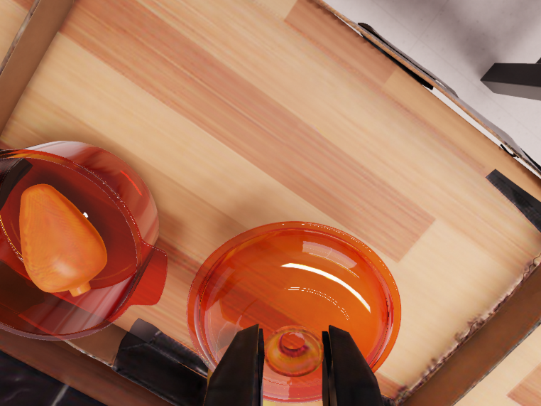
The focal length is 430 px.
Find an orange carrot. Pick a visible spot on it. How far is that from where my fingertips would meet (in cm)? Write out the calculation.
Where the fingertips would meet: at (293, 351), depth ≈ 16.1 cm
Orange carrot: at (64, 266), depth ≈ 18.4 cm
Ahead = object depth − fingertip depth = 18.4 − 16.1 = 2.3 cm
Right of the fingertips ≈ -9.7 cm
Down from the fingertips ≈ -2.9 cm
Total distance = √(ahead² + right² + down²) = √(2.3² + (-9.7)² + (-2.9)²) = 10.4 cm
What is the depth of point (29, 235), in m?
0.184
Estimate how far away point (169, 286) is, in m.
0.228
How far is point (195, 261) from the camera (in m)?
0.223
